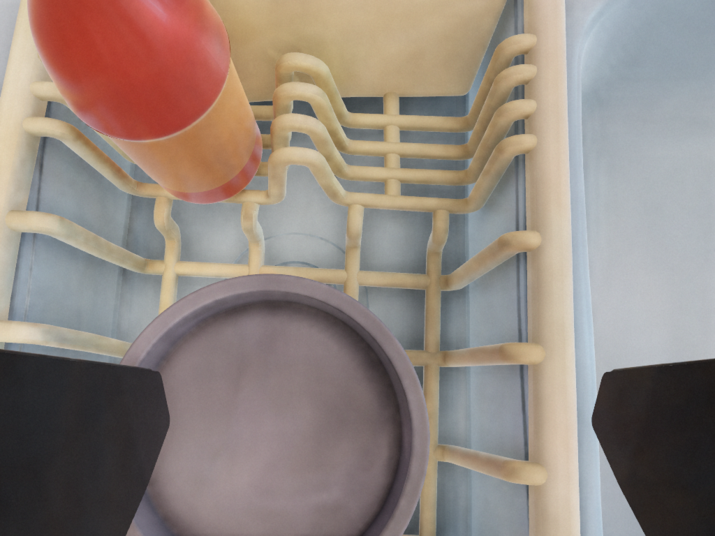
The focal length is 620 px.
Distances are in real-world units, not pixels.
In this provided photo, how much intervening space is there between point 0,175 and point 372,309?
4.21 inches

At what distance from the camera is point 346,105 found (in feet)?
0.681

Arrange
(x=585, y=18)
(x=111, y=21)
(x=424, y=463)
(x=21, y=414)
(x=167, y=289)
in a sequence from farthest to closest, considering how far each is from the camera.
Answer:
(x=167, y=289), (x=585, y=18), (x=424, y=463), (x=111, y=21), (x=21, y=414)

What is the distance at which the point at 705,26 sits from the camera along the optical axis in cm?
17.6

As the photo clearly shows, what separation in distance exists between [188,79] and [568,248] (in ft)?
0.281

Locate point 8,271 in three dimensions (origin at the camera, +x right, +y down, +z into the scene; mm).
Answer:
(-77, 1, 137)

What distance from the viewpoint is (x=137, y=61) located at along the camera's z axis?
0.342 feet

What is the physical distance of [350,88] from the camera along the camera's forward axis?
18.3cm

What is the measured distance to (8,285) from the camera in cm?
13.7

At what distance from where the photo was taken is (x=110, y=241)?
186 millimetres

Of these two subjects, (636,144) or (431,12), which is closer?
(431,12)

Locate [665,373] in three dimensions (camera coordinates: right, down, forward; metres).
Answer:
(0.041, 0.014, 0.082)

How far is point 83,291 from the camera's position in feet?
0.558

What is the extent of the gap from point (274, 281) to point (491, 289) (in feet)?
0.218

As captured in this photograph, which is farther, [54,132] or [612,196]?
[612,196]

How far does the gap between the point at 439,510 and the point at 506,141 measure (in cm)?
10.9

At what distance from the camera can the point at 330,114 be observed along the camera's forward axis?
165 mm
